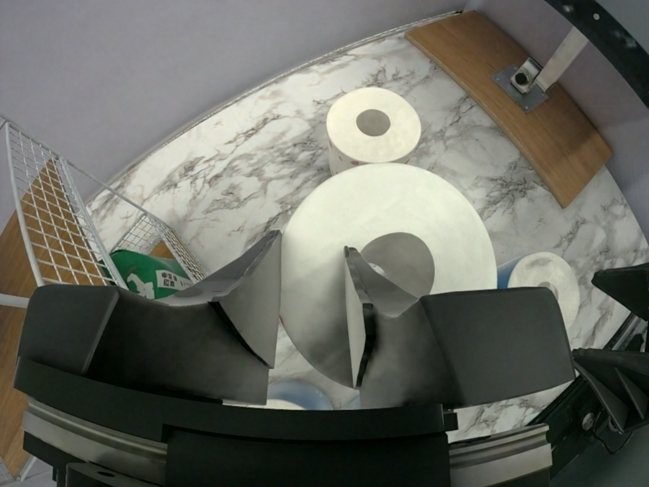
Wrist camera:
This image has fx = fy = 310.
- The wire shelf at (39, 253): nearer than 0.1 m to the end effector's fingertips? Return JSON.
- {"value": false}
